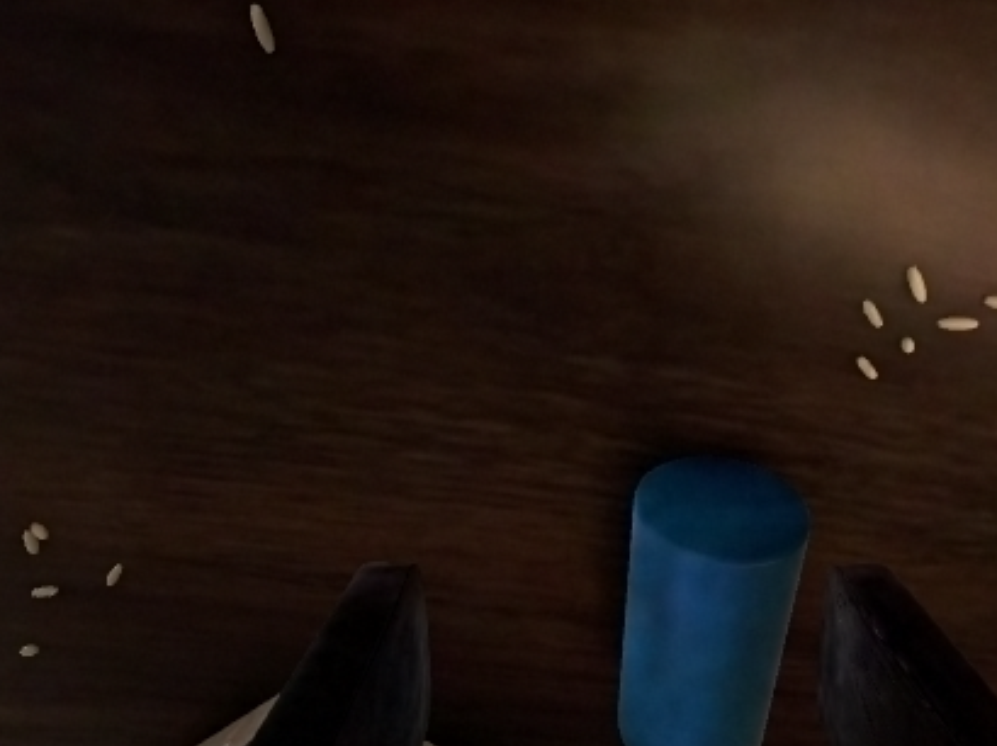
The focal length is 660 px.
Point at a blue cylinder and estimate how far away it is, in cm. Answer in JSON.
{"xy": [725, 584], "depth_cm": 10.4}
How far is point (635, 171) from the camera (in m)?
0.106
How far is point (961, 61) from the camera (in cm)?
9.9
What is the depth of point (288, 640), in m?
0.152
